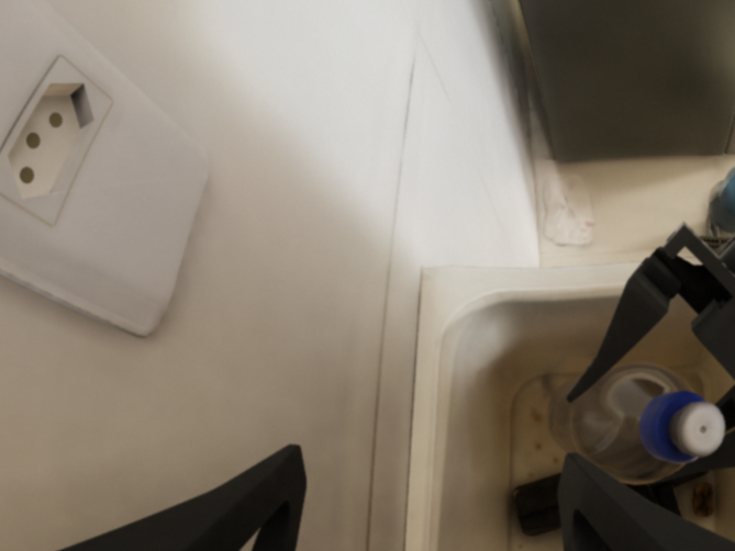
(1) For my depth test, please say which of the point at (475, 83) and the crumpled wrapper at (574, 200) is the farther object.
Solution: Measured from the camera, the farther of the point at (475, 83) and the crumpled wrapper at (574, 200) is the crumpled wrapper at (574, 200).
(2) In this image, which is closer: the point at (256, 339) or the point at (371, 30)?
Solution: Comparing how far the point at (256, 339) and the point at (371, 30) are from the camera, the nearer is the point at (256, 339).
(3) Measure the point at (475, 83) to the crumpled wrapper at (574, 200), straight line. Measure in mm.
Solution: A straight line from the point at (475, 83) to the crumpled wrapper at (574, 200) would be 772 millimetres long.
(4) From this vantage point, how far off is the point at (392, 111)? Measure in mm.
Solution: The distance between the lens and the point at (392, 111) is 336 millimetres.
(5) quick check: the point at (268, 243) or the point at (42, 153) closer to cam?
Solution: Between the point at (268, 243) and the point at (42, 153), the one closer to the camera is the point at (42, 153).
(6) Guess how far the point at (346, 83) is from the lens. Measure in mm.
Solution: The point at (346, 83) appears at a camera distance of 271 millimetres.
